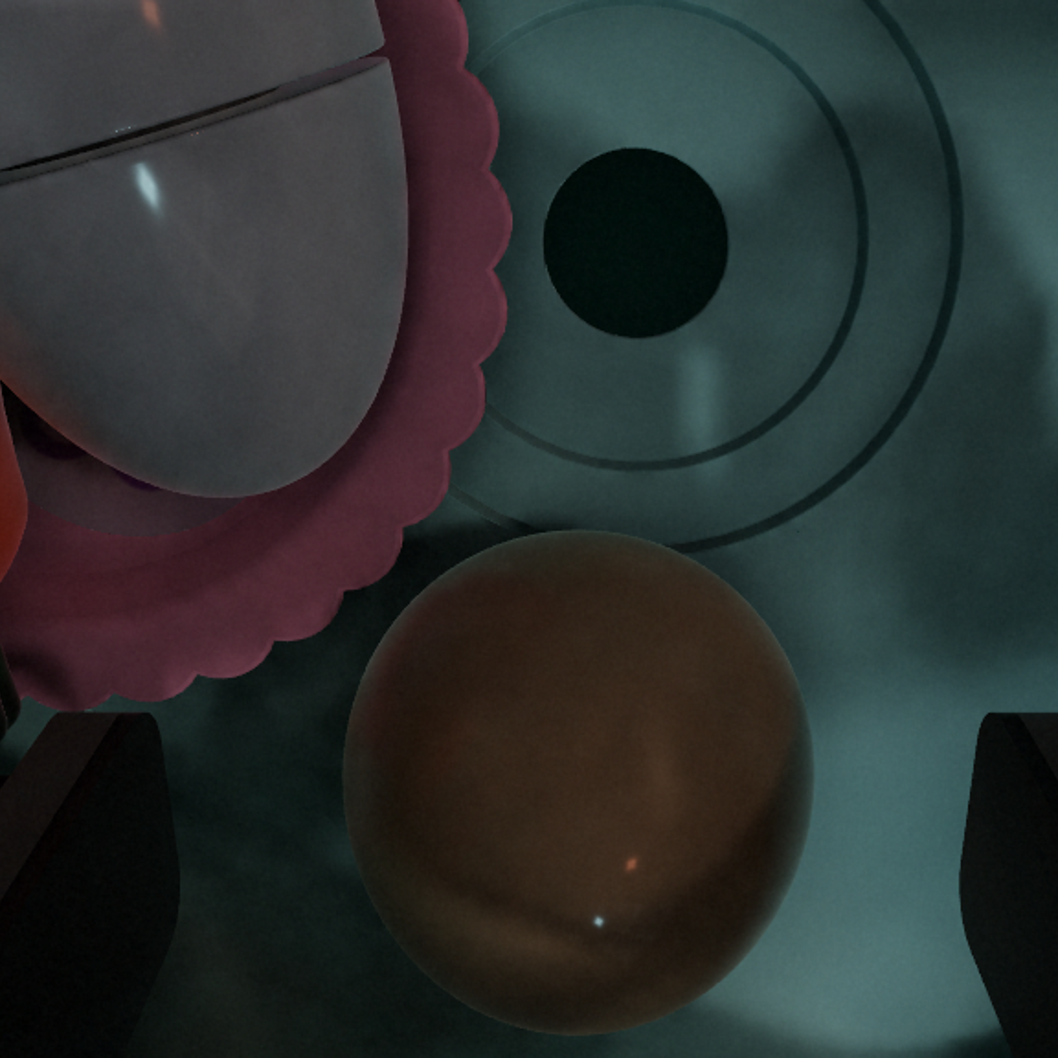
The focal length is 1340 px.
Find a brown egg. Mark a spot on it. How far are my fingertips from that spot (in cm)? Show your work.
Where the fingertips would meet: pixel (569, 806), depth ~ 11.2 cm
Brown egg: pixel (641, 796), depth ~ 10.0 cm
Forward = object depth - fingertip depth = 10.0 - 11.2 = -1.2 cm
Right of the fingertips ~ 0.6 cm
Down from the fingertips ~ -0.3 cm
Total distance = sqrt(forward**2 + right**2 + down**2) = sqrt((-1.2)**2 + 0.6**2 + (-0.3)**2) = 1.4 cm
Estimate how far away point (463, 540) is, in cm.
13.6
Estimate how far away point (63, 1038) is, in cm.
9.0
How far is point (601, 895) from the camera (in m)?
0.099
